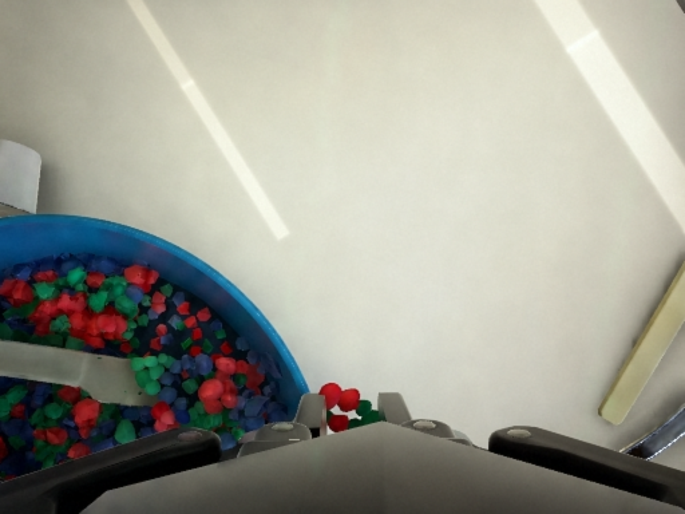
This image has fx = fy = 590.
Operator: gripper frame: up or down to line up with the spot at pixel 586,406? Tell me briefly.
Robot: Move the gripper down.
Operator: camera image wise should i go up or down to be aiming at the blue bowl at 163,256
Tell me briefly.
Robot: Head up to aim at the blue bowl at 163,256.
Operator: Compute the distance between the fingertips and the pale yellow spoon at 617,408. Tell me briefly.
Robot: About 5.3 in.
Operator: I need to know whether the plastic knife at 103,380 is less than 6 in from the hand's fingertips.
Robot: yes
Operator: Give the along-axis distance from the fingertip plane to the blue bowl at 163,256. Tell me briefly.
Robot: About 0.9 in.
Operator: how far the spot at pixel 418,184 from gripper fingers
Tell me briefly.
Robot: My estimate: 4.6 in.
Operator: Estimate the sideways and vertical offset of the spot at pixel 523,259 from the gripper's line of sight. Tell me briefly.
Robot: Just 2.9 in to the right and 1.9 in up.
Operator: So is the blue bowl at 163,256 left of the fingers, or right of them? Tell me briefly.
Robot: It's left for the blue bowl at 163,256.
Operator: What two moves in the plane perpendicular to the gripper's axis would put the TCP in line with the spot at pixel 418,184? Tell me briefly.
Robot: Move 1.2 in to the right and 3.1 in up.
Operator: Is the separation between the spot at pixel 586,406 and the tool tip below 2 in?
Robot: no
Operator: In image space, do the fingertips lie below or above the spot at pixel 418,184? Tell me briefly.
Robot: In the frame, the fingertips are below the spot at pixel 418,184.
